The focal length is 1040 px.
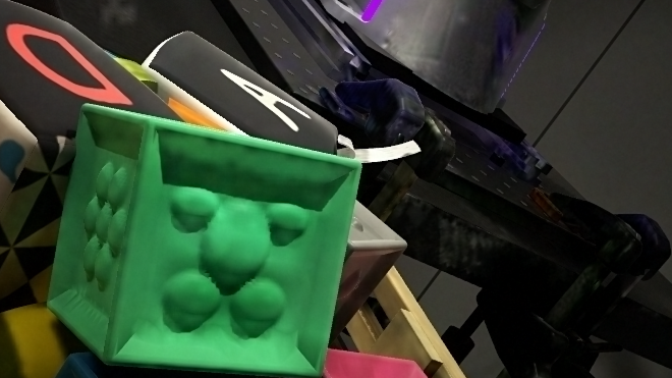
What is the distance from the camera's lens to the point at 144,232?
0.222 meters

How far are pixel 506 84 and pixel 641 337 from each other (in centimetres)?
21.9

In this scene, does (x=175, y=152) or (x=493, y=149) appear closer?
(x=175, y=152)

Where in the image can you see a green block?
[204, 249]

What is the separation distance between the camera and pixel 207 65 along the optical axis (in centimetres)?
37.6

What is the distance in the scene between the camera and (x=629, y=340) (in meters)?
0.771

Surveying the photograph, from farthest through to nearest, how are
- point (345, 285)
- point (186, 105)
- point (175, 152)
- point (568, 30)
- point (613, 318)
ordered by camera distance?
point (568, 30)
point (613, 318)
point (186, 105)
point (345, 285)
point (175, 152)

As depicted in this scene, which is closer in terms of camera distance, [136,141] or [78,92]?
[136,141]

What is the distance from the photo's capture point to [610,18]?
2.019 m

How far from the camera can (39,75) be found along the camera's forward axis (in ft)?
0.923

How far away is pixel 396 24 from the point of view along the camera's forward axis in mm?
752

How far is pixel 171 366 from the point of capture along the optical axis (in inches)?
8.92

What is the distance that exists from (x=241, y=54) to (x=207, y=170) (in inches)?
17.62

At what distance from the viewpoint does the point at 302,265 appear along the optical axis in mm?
244

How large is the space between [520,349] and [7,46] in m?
0.505

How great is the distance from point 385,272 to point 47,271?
10.8 cm

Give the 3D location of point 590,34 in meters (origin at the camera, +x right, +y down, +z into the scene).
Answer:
(0.500, -0.305, 2.048)

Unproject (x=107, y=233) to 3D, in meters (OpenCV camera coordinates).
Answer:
(-0.053, 0.010, 0.239)
